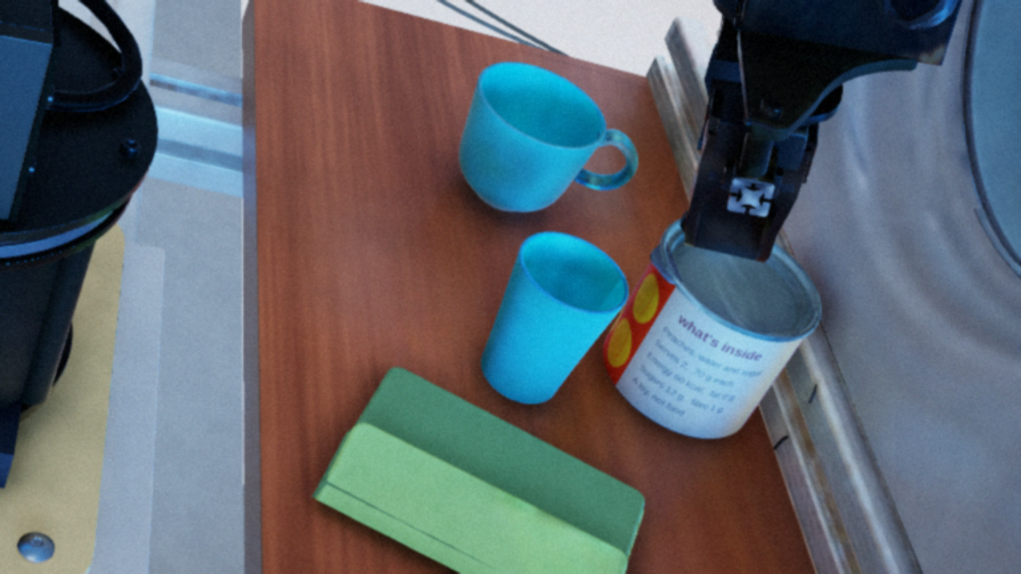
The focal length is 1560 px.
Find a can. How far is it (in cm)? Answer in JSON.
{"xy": [698, 389], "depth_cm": 57.0}
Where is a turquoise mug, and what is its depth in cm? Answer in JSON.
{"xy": [533, 164], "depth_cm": 61.4}
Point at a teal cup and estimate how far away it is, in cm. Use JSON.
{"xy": [559, 316], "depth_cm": 52.9}
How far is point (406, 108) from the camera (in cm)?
67.7
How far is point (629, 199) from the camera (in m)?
0.692
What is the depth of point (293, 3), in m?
0.705
